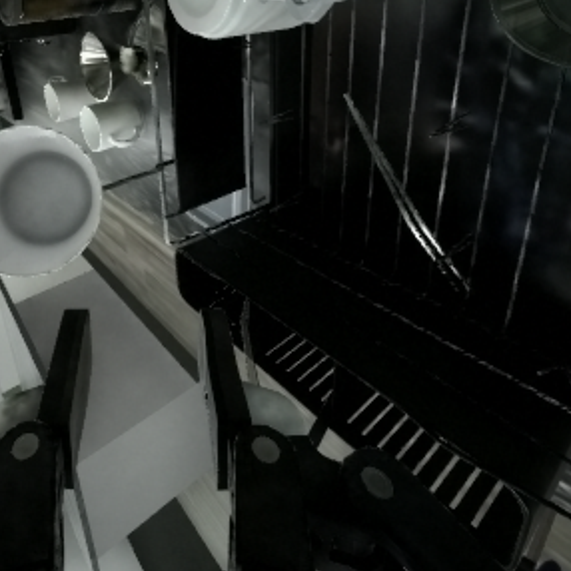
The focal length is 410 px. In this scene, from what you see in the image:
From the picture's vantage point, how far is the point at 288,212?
1.453 feet

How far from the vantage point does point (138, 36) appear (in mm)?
371

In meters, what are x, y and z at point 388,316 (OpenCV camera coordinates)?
(0.059, 0.007, 0.338)

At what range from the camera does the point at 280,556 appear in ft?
0.279

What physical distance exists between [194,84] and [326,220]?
0.189 metres

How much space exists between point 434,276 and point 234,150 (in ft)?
0.601

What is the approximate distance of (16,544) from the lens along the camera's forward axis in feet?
0.239

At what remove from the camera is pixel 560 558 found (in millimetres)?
1769

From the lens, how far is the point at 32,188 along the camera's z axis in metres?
0.222

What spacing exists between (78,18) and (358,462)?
83.3 cm

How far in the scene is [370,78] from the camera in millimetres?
340

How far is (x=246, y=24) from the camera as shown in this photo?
23.6 cm

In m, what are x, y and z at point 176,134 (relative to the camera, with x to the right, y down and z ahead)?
(-0.088, -0.127, 0.318)
